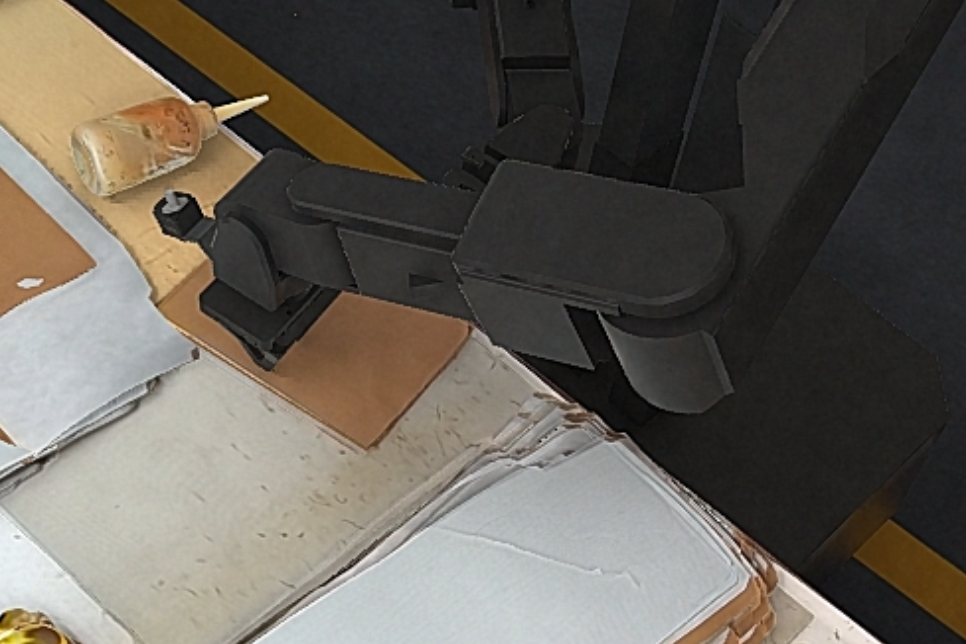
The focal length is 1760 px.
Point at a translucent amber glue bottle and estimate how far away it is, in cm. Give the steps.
Location: (143, 131)
Opposite edges: (75, 165), (203, 122)
Apparent size = √((203 - 75)² + (165 - 122)²) = 135 px
Actual size ≈ 11.0 cm
Distance from the camera = focal length × actual size / apparent size = 1760 × 11.0 / 135 = 143.4 cm
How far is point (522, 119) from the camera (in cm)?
149.0
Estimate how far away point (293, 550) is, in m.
1.27
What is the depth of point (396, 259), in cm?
112.3
